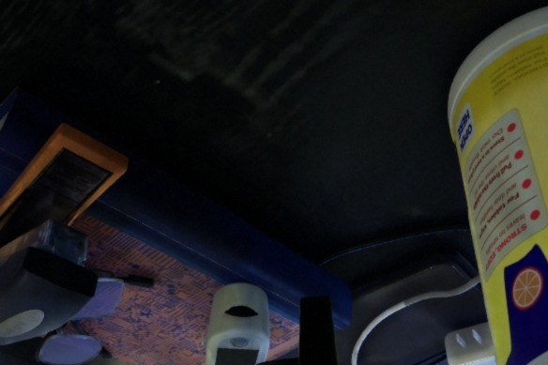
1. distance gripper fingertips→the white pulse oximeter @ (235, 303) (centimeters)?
24.1 centimetres
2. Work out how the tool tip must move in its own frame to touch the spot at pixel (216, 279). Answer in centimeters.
left 8.7 centimetres, down 8.1 centimetres, forward 22.3 centimetres
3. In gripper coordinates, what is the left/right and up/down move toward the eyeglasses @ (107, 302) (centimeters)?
left 14.8 centimetres, down 9.1 centimetres
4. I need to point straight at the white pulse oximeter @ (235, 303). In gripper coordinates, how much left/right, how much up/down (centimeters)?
left 7.4 centimetres, down 9.1 centimetres
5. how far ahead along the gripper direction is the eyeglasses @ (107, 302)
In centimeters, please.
21.1 centimetres
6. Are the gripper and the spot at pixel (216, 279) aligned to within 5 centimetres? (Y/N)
N
